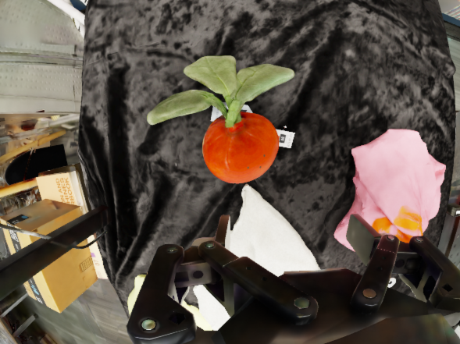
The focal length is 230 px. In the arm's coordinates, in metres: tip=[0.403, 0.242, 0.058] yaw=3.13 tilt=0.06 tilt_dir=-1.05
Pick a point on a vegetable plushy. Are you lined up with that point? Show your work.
Vegetable plushy: at (245, 159)
Where the gripper would land: (277, 182)
Offset right in the picture ≈ -0.036 m
Offset up in the picture ≈ 0.038 m
Picture right, in the arm's axes = (cos(yaw), sin(yaw)) = (cos(3.13), sin(3.13)) = (-1.000, 0.012)
Picture up, in the arm's axes = (-sin(yaw), cos(yaw)) = (-0.012, -1.000)
Move = offset right × picture right + offset up × picture up = -0.036 × (-1.000, 0.012) + 0.038 × (-0.012, -1.000) = (0.036, -0.038) m
Target = tip + move = (0.403, 0.242) + (0.036, -0.038) = (0.439, 0.204) m
Length of the move = √(0.036² + (-0.038)²) = 0.052 m
Lined up (within 0.02 m)? 0.052 ≥ 0.02, so no
